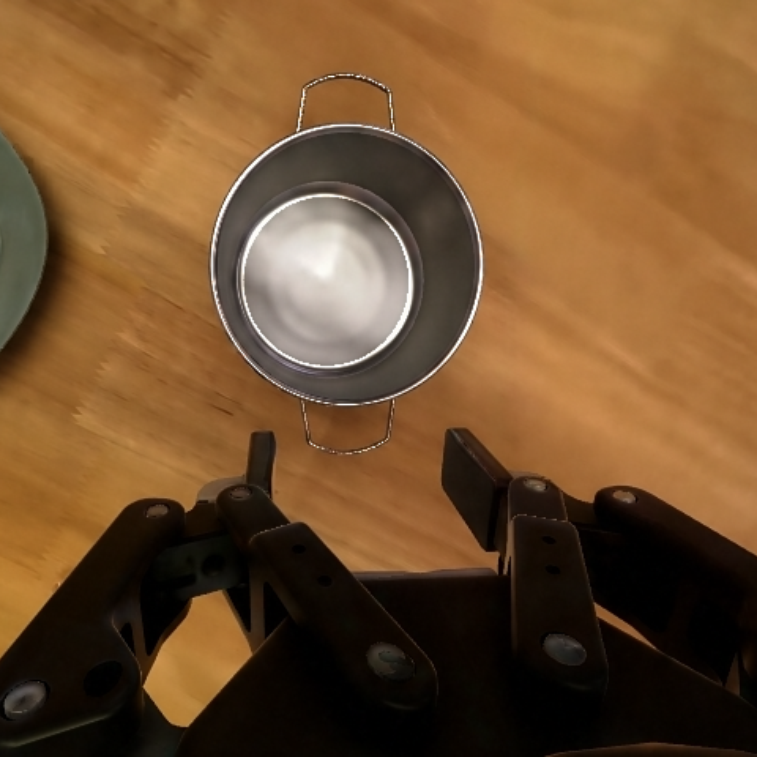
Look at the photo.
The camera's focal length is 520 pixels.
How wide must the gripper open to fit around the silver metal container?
9.6cm
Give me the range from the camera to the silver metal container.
24.5cm
